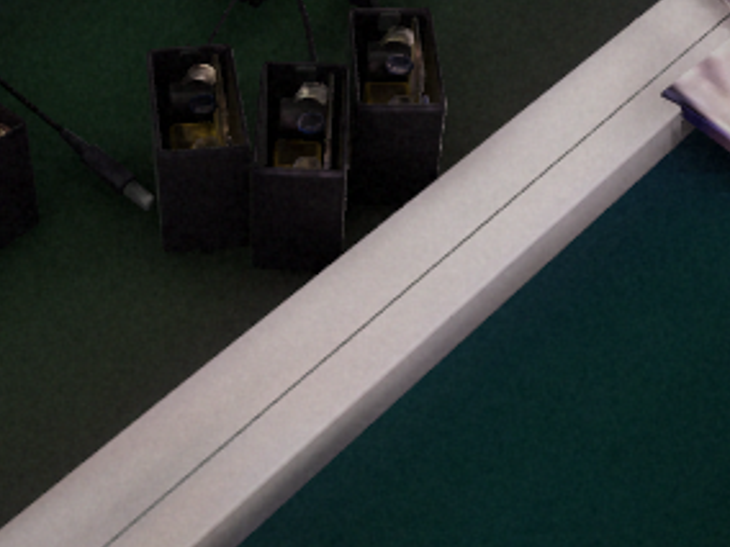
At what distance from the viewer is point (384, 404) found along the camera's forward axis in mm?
373

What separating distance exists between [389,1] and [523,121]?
9.8 cm

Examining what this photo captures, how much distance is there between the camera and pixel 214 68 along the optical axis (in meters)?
0.414

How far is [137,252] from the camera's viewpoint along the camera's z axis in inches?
16.26

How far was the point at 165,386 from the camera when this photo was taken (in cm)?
37.7

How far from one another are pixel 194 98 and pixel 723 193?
6.54 inches

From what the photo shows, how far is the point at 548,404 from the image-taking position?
38.1cm

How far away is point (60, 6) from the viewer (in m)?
0.500

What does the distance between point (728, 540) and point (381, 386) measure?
0.092 m

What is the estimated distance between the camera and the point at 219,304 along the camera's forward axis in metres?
0.400

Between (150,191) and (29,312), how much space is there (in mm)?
61

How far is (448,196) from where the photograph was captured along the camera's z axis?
0.413m

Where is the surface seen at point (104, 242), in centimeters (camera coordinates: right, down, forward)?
(-7.8, -0.9, 41.5)

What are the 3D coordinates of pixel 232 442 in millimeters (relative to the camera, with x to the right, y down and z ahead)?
(-33, 42, 345)

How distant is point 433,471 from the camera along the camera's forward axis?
0.363 m

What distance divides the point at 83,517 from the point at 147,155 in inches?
5.99

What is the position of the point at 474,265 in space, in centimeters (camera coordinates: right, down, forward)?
(3.0, -0.2, 39.4)

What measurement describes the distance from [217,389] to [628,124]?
6.45 inches
